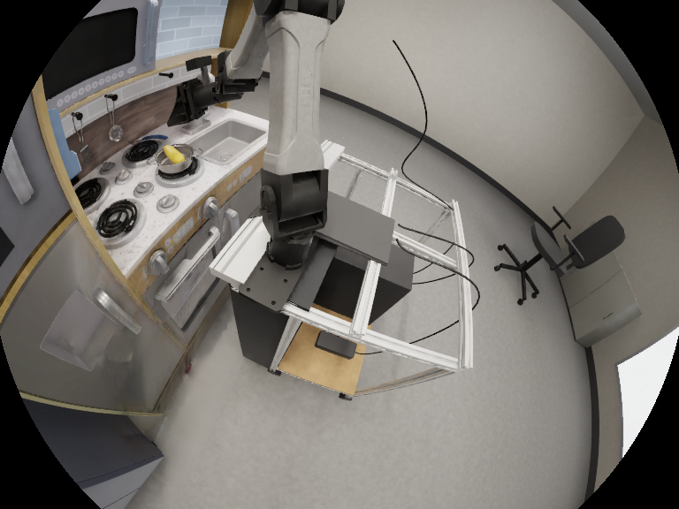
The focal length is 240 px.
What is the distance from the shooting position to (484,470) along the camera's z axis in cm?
74.6

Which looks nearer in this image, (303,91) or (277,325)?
(303,91)

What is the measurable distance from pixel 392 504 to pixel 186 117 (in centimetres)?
149.5

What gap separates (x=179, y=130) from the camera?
57.4 centimetres

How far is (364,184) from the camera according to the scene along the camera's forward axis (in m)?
1.793

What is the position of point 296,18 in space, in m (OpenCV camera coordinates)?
(-0.045, -0.249, 0.163)

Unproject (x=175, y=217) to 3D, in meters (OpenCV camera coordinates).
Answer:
(-0.332, -0.074, 0.405)

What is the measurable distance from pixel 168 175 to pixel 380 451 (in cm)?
119.5

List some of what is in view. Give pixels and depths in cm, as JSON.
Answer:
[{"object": "silver metal pot", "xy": [162, 160], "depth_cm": 44.9}]

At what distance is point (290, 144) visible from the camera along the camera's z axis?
0.795 ft

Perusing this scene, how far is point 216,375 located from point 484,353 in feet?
4.746

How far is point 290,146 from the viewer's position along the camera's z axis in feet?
0.795

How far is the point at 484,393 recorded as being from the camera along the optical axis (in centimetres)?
104.5

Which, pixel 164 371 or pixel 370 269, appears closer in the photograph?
pixel 370 269

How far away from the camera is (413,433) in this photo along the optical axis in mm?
833

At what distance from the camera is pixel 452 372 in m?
0.379

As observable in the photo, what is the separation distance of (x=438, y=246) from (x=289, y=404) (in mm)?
1403

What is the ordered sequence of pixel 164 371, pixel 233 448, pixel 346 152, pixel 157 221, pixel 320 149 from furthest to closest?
pixel 346 152, pixel 233 448, pixel 164 371, pixel 157 221, pixel 320 149
